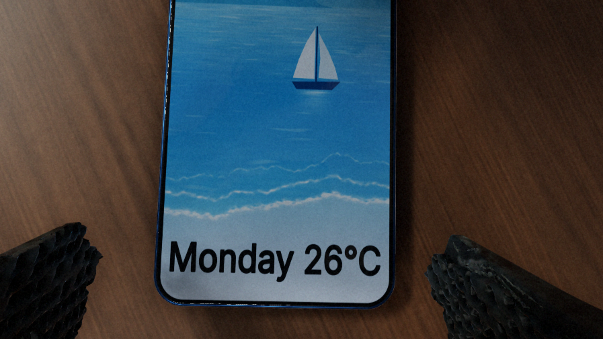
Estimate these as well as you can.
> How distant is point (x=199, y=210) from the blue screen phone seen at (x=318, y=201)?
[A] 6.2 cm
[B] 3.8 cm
B
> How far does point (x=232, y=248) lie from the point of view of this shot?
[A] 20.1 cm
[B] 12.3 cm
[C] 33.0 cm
B
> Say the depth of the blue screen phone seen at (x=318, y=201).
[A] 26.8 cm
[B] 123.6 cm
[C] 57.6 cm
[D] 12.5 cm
D
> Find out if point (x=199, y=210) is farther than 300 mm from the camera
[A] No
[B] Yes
A
